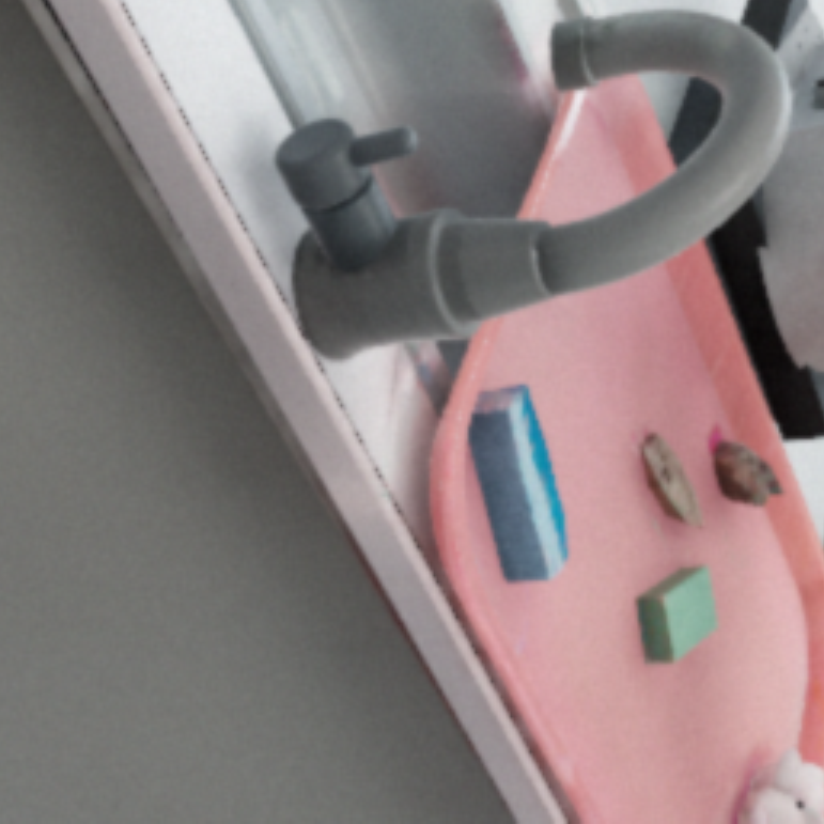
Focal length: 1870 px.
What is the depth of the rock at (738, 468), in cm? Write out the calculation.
Physical span ≈ 3.7 cm
Endpoints: (722, 439), (760, 506)
Span in pixels = √((760 − 722)² + (506 − 439)²) = 77 px
Depth = focal length × physical span / span in pixels = 1870 × 3.7 / 77 = 89.9 cm
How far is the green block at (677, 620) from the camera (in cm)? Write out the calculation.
Physical span ≈ 3.6 cm
Endpoints: (670, 574), (683, 653)
Span in pixels = √((683 − 670)² + (653 − 574)²) = 80 px
Depth = focal length × physical span / span in pixels = 1870 × 3.6 / 80 = 84.2 cm
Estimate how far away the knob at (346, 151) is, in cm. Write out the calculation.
Physical span ≈ 2.3 cm
Endpoints: (330, 119), (363, 185)
Span in pixels = √((363 − 330)² + (185 − 119)²) = 74 px
Depth = focal length × physical span / span in pixels = 1870 × 2.3 / 74 = 58.1 cm
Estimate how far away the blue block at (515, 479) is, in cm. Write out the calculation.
Physical span ≈ 7.0 cm
Endpoints: (493, 391), (542, 579)
Span in pixels = √((542 − 493)² + (579 − 391)²) = 194 px
Depth = focal length × physical span / span in pixels = 1870 × 7.0 / 194 = 67.5 cm
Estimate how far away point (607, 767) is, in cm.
73.3
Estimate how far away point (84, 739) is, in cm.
73.2
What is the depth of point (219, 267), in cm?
55.6
